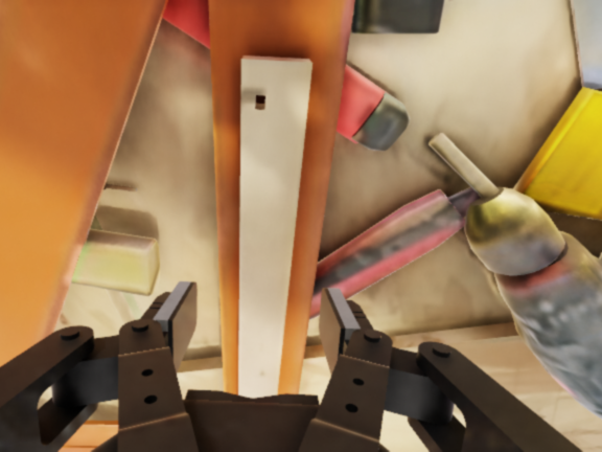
distance from camera to the pale wooden strip at (269, 213)	0.189 metres
pixel (380, 4) observed depth	0.159 metres
pixel (255, 55) observed depth	0.159 metres
pixel (284, 30) depth from viewpoint	0.155 metres
est. distance pixel (380, 4) to the pale wooden strip at (269, 213)	0.109 metres
